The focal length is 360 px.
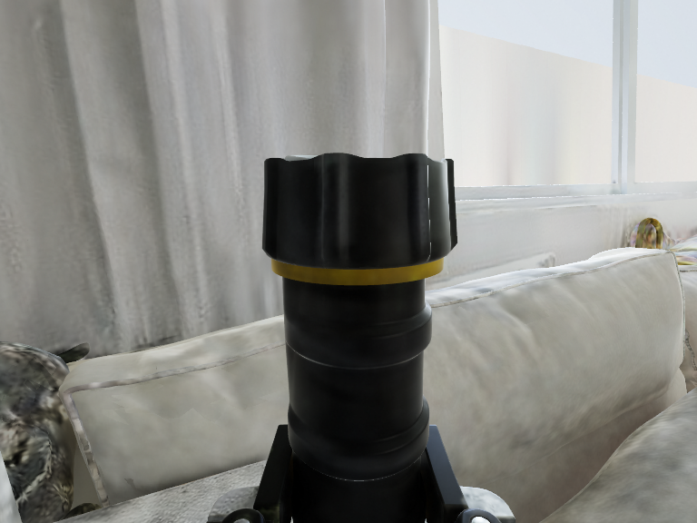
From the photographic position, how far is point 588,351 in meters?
0.476

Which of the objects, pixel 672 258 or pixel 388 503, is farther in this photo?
pixel 672 258

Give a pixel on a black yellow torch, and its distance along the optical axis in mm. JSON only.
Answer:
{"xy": [362, 477], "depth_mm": 95}

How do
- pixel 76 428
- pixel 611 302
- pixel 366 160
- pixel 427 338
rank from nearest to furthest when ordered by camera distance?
pixel 366 160
pixel 427 338
pixel 76 428
pixel 611 302

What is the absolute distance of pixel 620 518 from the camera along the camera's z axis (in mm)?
358

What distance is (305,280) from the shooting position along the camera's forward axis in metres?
0.086

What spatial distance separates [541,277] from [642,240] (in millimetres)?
802

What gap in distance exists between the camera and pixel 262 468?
0.283 meters

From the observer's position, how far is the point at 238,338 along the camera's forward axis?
14.84 inches

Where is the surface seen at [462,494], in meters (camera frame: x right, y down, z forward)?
(0.031, 0.064, 0.100)

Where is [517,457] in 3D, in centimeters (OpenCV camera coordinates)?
(21.0, 24.2, 45.0)

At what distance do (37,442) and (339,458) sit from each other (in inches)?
13.01

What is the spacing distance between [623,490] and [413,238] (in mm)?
487

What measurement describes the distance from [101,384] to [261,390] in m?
0.123

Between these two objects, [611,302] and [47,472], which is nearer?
[47,472]

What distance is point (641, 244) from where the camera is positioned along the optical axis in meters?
1.077

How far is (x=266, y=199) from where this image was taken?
89 millimetres

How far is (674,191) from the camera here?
143.0cm
